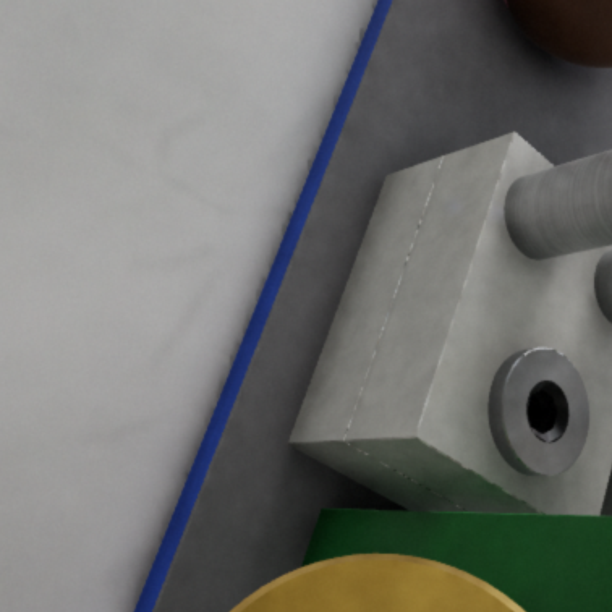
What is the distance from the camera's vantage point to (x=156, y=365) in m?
0.23

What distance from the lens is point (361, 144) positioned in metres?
0.26

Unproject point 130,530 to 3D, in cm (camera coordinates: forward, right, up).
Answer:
(22.5, -3.5, -4.5)

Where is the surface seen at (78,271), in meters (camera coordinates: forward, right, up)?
(0.227, -0.045, 0.007)

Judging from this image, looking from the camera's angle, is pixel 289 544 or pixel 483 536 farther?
pixel 289 544

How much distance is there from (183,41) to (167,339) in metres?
0.07

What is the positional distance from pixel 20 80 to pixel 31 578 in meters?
0.10

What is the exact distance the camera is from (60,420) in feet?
0.72

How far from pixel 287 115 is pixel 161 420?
7.8cm

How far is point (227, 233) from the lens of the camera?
0.25m

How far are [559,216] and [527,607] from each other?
7.6 cm

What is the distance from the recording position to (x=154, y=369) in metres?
0.23

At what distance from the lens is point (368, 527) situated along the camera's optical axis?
22.4 centimetres

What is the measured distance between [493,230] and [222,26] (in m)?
0.08

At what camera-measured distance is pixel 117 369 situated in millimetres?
229

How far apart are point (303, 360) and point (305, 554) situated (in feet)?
0.14

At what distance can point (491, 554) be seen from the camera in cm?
19.2

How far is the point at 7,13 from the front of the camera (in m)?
0.23

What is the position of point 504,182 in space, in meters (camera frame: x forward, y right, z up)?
(0.225, 0.041, 0.025)

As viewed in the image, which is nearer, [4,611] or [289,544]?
[4,611]
